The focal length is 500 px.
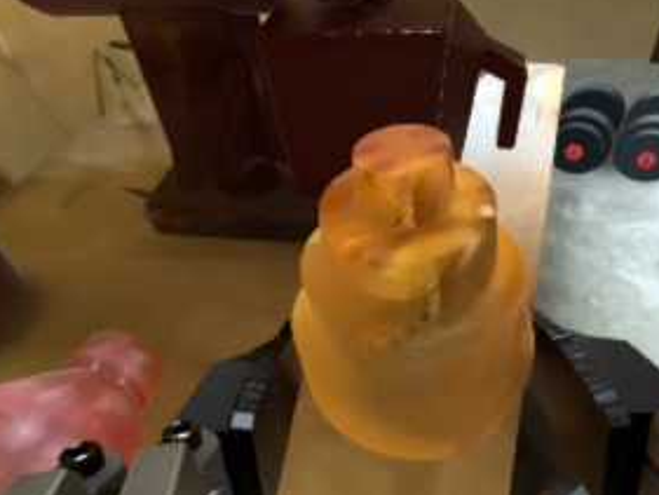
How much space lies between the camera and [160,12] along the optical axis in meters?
0.308

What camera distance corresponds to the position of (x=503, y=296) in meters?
0.092

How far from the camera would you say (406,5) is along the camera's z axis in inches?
11.37

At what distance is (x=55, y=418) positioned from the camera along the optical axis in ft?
0.547

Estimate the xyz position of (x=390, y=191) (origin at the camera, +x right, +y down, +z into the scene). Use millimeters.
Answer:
(11, -8, 86)

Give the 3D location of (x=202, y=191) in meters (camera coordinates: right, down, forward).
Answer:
(-0.088, -0.035, 0.370)

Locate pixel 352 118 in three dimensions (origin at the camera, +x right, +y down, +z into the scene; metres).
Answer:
(0.015, -0.069, 0.297)

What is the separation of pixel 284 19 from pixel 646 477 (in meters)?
0.280

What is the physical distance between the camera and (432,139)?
9.2cm

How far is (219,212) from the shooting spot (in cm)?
35.0

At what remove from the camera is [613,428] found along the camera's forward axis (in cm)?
6.9

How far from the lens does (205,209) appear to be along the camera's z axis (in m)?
0.353

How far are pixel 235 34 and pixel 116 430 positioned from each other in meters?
0.231

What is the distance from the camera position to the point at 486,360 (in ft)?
0.299
